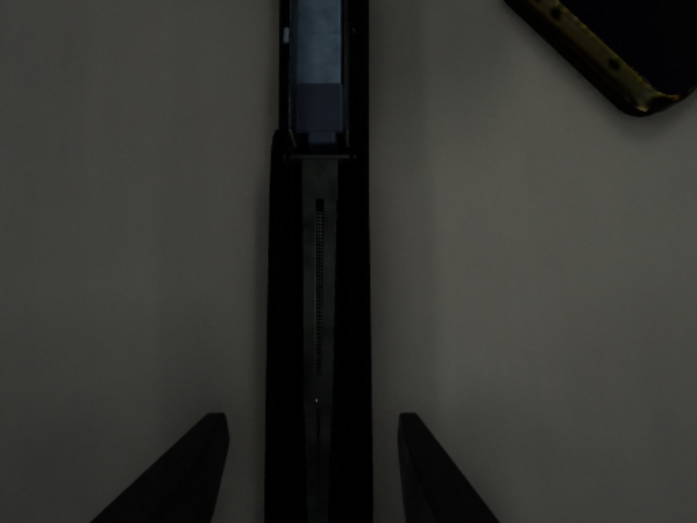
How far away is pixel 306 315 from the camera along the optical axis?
0.096 metres

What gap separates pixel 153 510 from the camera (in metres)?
0.063

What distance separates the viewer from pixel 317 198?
0.330 ft

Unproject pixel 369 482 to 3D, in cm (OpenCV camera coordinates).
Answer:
(0.5, 5.6, 9.4)

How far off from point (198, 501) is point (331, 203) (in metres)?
0.074

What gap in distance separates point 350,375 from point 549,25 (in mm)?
139

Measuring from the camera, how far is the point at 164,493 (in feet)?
0.217

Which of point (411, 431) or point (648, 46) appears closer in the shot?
point (411, 431)

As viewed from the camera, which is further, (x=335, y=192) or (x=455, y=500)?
(x=335, y=192)

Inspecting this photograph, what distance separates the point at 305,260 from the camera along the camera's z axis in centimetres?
9.8

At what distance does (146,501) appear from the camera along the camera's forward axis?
6.5 cm

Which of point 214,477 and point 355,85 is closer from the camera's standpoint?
point 214,477

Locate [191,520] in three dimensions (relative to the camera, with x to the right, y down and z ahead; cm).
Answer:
(-3.1, 5.1, 7.3)

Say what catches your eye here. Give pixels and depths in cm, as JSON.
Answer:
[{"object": "black stapler", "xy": [316, 411], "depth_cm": 9.3}]

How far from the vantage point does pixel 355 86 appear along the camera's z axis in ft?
0.409

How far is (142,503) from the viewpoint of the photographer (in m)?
0.064

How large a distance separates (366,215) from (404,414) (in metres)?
0.050

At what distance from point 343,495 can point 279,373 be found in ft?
0.124
